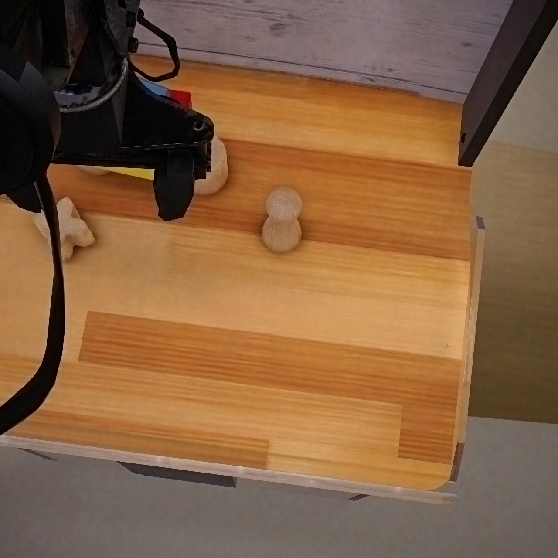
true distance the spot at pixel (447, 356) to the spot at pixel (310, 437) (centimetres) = 9.5
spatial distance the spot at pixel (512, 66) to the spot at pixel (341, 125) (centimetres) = 15.0
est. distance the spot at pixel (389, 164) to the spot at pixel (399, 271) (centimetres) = 7.0
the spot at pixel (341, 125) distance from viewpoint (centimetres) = 59.9
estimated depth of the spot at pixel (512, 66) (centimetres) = 46.9
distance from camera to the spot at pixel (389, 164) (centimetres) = 59.3
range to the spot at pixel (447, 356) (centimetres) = 56.2
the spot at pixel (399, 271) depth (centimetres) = 57.4
